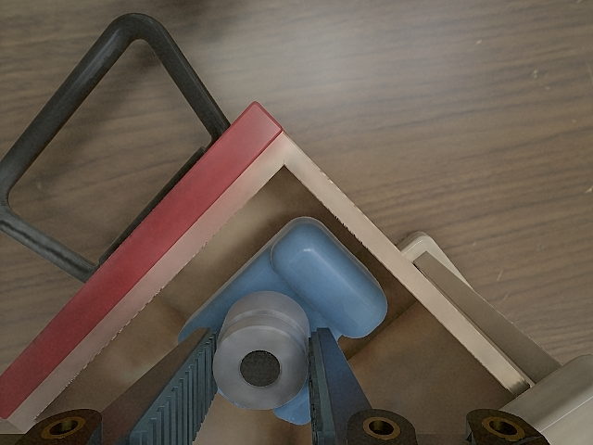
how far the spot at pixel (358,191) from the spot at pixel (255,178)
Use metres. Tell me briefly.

Somewhere around 0.104 m.

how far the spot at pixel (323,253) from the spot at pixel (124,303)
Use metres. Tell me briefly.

Somewhere around 0.064 m.

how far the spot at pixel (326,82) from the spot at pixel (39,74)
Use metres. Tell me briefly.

Somewhere around 0.128 m.

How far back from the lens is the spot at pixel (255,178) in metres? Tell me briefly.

Roughly 0.082 m.

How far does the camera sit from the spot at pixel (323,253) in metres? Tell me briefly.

0.121 m or so.

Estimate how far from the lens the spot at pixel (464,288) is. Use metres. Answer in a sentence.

The camera is 0.140 m from the spot at pixel (464,288).

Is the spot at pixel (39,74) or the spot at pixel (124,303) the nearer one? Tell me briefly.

Looks like the spot at pixel (124,303).

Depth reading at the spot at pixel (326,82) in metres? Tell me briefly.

0.159 m, roughly.

